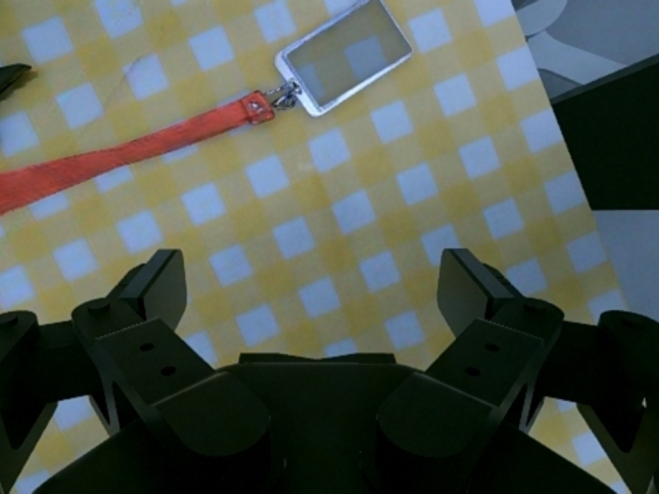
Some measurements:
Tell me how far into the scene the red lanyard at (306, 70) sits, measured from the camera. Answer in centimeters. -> 34.5 centimeters
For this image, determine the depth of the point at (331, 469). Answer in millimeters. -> 61 millimeters
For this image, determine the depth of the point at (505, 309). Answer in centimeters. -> 10.4 centimeters
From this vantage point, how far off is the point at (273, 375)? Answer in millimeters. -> 80 millimeters
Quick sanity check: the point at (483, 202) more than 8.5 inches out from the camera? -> yes
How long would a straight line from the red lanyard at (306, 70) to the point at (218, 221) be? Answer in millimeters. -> 138 millimeters
